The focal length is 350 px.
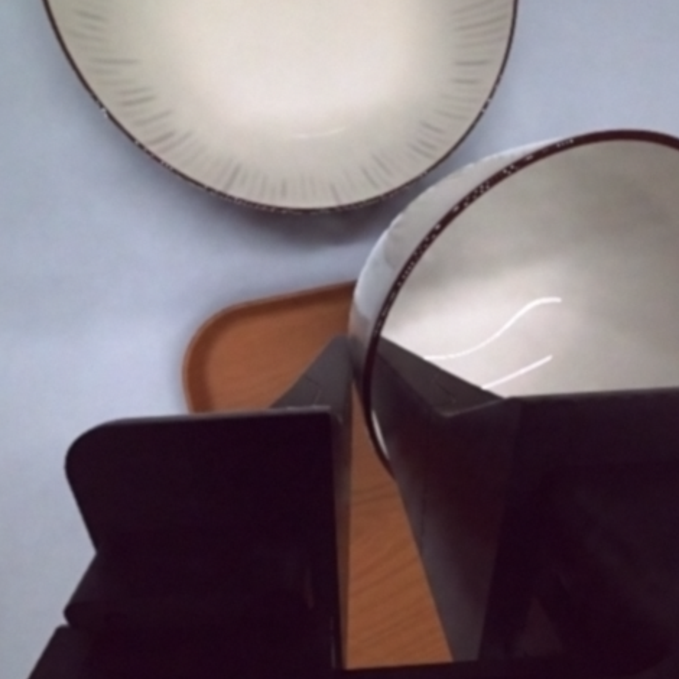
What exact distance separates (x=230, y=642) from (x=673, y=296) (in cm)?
15.4

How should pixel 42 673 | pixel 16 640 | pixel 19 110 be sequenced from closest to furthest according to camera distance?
pixel 42 673 → pixel 19 110 → pixel 16 640

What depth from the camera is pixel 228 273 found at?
15.9 centimetres

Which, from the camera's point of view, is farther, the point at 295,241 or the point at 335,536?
the point at 295,241

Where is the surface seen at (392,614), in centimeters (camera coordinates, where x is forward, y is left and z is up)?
(20.9, -2.7, -14.3)

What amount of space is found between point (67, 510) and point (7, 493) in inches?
1.03

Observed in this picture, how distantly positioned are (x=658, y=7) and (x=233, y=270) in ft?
0.87

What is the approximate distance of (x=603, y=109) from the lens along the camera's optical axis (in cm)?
17.9

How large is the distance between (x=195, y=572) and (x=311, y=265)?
142 mm

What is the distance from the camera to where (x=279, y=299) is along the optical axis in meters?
0.15

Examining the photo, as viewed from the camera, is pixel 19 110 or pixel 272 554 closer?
pixel 272 554

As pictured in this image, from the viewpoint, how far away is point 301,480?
4.1 centimetres

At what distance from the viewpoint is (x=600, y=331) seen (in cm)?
14.4

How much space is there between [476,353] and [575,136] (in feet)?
0.34

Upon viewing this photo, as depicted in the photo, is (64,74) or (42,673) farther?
(64,74)

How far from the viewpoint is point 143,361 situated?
160mm

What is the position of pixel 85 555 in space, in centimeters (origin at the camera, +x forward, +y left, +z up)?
(17.4, 12.1, -9.9)

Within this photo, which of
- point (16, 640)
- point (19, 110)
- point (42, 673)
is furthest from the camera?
point (16, 640)

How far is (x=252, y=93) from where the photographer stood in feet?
0.45

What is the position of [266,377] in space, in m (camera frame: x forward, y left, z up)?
(0.169, 0.036, -0.016)

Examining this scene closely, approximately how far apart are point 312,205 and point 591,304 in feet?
0.39

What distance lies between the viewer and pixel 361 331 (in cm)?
9.0

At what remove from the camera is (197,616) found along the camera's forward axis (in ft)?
0.13
